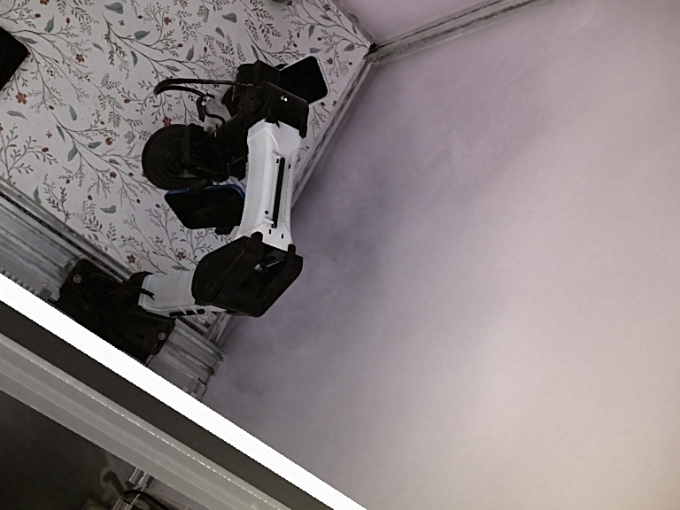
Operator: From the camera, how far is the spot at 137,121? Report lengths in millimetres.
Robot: Looks like 1410mm.
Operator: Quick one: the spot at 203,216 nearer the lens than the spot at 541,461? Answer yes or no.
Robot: no
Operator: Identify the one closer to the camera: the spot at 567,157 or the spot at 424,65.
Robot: The spot at 567,157.
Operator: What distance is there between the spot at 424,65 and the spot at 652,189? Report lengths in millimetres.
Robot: It comes to 742mm.
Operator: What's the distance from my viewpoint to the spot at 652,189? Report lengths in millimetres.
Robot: About 982mm.
